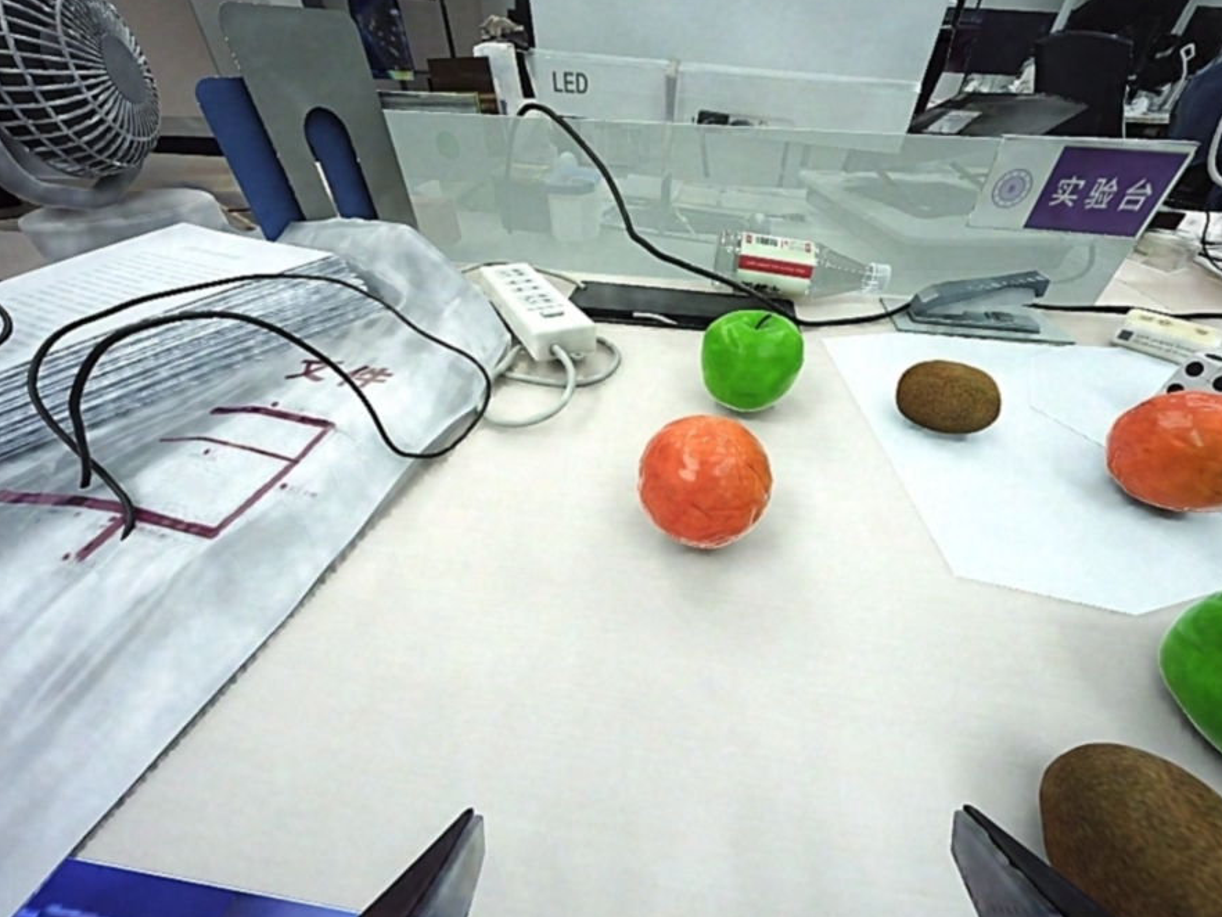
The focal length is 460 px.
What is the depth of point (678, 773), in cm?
18.8
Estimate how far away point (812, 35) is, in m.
0.547
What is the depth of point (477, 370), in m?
0.390
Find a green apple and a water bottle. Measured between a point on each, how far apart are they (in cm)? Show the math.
Green apple: at (746, 377), depth ≈ 33.4 cm
Water bottle: at (795, 268), depth ≈ 50.8 cm
Offset in the image plane ≈ 17.2 cm
Depth offset = 50.8 - 33.4 = 17.4 cm
Total distance = √(offset in the image plane² + depth offset²) = √(17.2² + 17.4²) = 24.5 cm
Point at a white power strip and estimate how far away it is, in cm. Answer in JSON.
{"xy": [547, 316], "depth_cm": 40.2}
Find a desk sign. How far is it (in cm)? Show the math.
Location: (1140, 175)
Opposite edges: (985, 180), (1167, 191)
Apparent span = √((1167 - 985)² + (191 - 180)²) = 182 px
Actual span ≈ 18.1 cm
Distance from the camera = focal length × actual span / apparent span = 460 × 18.1 / 182 = 45.7 cm
